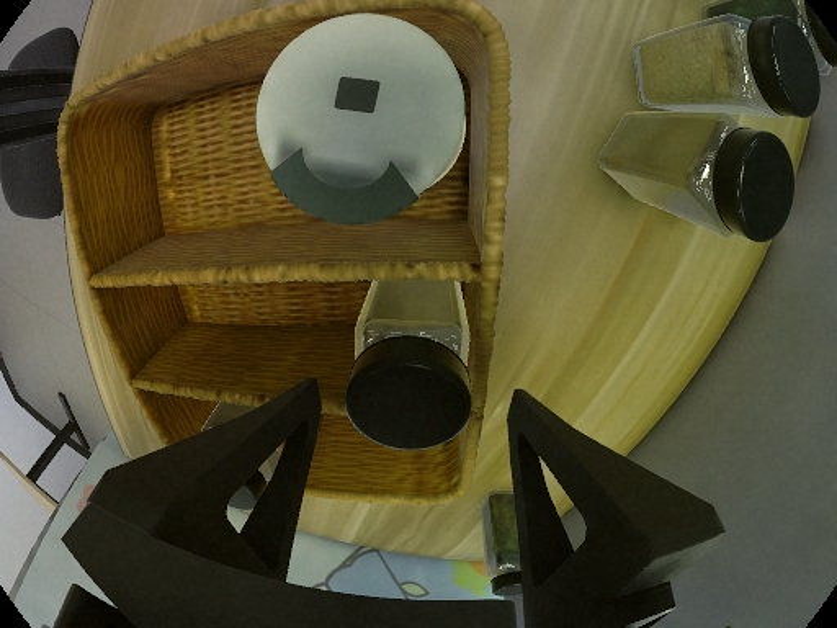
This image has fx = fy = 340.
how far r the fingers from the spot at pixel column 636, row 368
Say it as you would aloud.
two hundred eighteen millimetres

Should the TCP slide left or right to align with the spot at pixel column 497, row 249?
right

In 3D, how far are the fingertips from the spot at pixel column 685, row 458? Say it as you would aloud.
two hundred seventy-eight millimetres

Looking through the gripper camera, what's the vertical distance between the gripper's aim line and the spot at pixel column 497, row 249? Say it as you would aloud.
up forty-four millimetres

